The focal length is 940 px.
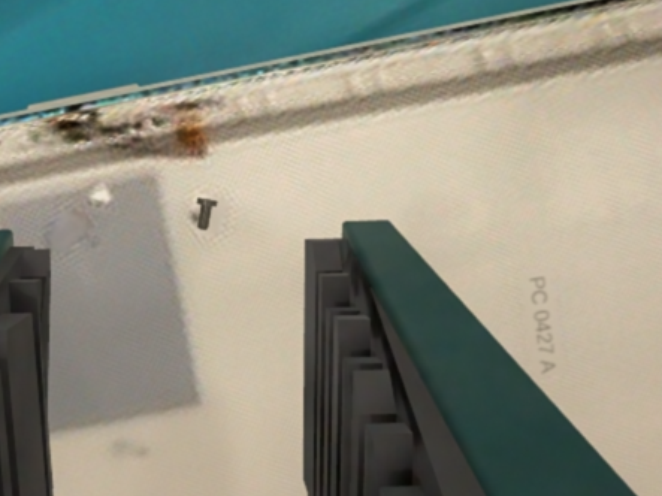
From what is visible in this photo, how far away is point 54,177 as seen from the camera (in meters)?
0.117

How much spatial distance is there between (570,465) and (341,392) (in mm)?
18

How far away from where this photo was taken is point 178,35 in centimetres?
12.1

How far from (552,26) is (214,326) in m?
0.058

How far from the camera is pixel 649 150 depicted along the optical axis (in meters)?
0.129

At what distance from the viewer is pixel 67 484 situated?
12.3cm

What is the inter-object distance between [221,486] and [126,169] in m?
0.044

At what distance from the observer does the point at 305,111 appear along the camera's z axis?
0.398ft

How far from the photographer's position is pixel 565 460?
45 millimetres

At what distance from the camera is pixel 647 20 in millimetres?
127

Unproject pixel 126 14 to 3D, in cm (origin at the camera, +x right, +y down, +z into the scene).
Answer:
(-2.7, -3.1, 11.9)

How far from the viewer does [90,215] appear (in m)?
0.119

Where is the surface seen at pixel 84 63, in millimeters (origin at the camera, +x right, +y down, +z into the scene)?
(-32, -24, 119)

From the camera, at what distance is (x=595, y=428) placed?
0.133 metres

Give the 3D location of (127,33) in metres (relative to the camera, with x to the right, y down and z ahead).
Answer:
(-0.027, -0.028, 0.120)

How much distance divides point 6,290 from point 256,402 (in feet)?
0.212
